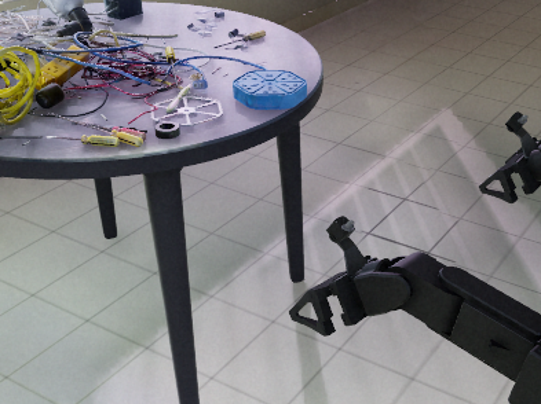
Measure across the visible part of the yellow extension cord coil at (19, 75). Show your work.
Actual size: about 13.8 cm
Edges: (19, 47), (19, 120)
Size in the image = 120 - 47 = 73 px
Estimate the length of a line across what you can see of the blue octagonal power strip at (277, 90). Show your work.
Actual size: about 14.9 cm
Edges: (232, 90), (306, 90)
Size in the image = 306 - 232 = 74 px
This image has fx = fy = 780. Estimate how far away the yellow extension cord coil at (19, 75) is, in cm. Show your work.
Depth = focal length * actual size / size in the image = 780 * 13.8 / 73 = 147.5 cm
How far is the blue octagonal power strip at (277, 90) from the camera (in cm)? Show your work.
Depth = focal length * actual size / size in the image = 780 * 14.9 / 74 = 157.1 cm
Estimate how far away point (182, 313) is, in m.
1.609
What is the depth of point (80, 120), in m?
1.482
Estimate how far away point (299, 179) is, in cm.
210.2
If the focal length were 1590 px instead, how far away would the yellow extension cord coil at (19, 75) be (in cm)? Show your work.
Depth = focal length * actual size / size in the image = 1590 * 13.8 / 73 = 300.6 cm
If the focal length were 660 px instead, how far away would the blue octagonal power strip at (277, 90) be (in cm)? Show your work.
Depth = focal length * actual size / size in the image = 660 * 14.9 / 74 = 132.9 cm
